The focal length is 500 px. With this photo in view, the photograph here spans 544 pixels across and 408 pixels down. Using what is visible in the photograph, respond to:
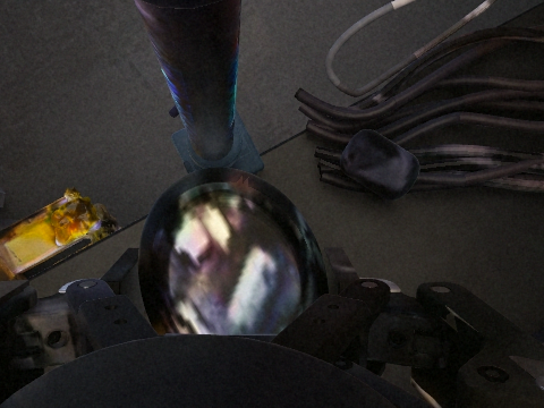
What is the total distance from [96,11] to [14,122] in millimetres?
298

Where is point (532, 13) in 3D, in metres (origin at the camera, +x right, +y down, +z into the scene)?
(0.133, -0.098, 0.260)

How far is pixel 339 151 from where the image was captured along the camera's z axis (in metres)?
0.238

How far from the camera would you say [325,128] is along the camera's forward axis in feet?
0.781

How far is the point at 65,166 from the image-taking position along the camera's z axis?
104.1 cm

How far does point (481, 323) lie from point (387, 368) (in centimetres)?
13.3

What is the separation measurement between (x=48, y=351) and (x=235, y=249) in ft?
0.195

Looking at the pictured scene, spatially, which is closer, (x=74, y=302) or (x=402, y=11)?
(x=74, y=302)

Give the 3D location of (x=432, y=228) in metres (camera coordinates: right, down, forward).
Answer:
(0.078, 0.012, 0.247)

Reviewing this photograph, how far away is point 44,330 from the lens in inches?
5.28

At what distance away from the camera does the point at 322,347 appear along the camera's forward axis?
0.323 ft

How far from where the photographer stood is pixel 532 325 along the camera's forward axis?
0.815 feet

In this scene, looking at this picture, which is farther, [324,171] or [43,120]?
[43,120]

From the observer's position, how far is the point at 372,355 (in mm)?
142

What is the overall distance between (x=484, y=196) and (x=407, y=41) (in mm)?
981

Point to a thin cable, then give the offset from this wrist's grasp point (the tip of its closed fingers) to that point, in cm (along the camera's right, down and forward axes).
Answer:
(338, 83), offset (4.7, -8.5, 4.9)

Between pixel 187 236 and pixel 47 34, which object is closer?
pixel 187 236

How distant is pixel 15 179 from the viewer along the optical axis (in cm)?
102.9
